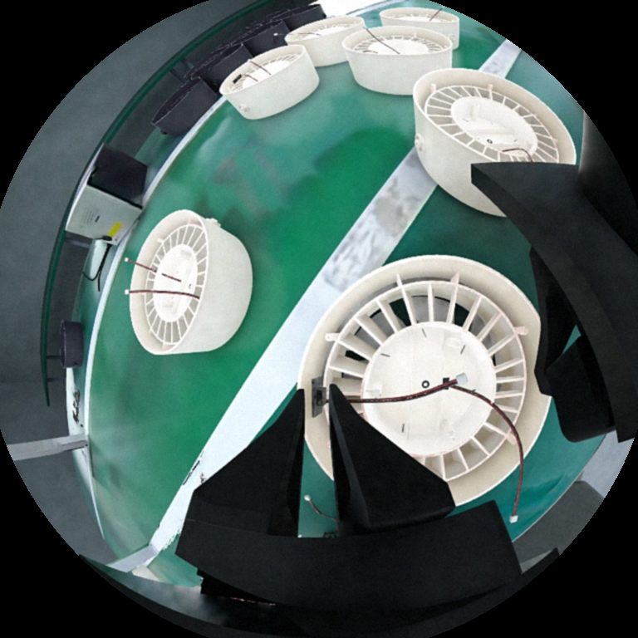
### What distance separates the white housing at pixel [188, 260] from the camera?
219 millimeters

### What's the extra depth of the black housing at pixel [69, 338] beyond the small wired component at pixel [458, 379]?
292 millimeters

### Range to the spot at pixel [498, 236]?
142 millimeters

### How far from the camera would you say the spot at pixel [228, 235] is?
205 millimeters

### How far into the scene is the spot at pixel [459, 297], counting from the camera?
131 millimeters

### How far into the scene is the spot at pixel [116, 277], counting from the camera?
347 millimeters

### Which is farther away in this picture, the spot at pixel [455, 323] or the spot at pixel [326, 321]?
the spot at pixel [455, 323]

